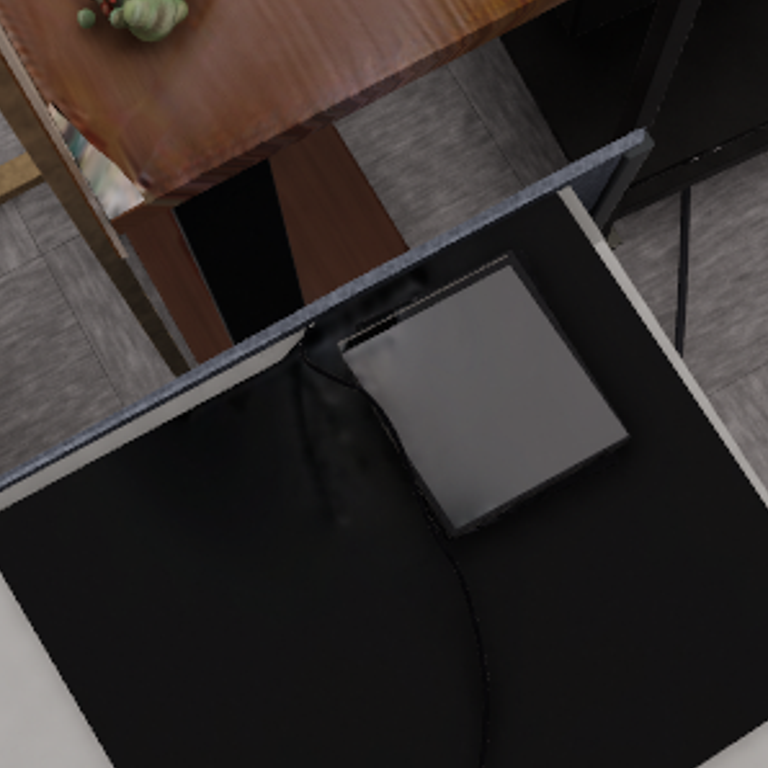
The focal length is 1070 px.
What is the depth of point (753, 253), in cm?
138.9
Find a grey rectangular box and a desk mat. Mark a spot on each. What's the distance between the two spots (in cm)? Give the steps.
Grey rectangular box: pixel (480, 408), depth ~ 59.7 cm
Desk mat: pixel (346, 694), depth ~ 58.7 cm
Difference across the image ~ 17.5 cm
Depth difference = 59.7 - 58.7 = 1.0 cm
Distance = sqrt(difference across the image**2 + depth difference**2) = sqrt(17.5**2 + 1.0**2) = 17.5 cm
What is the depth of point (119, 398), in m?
1.38
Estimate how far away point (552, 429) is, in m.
0.59
